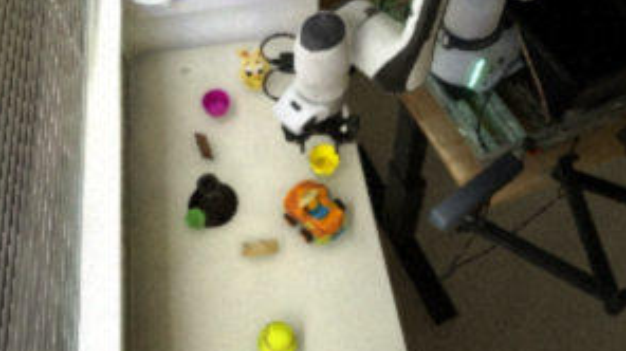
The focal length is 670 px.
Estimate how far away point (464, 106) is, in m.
1.423
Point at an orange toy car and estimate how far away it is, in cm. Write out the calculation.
Position in the image: (316, 204)
Endpoints: (292, 189), (338, 235)
Span in the image = sqrt((338 - 292)^2 + (235 - 189)^2) = 65 px
True span: about 11.7 cm
Distance = focal length * true span / span in the image = 670 * 11.7 / 65 = 120.6 cm
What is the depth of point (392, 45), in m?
1.011
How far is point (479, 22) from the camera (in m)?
1.294
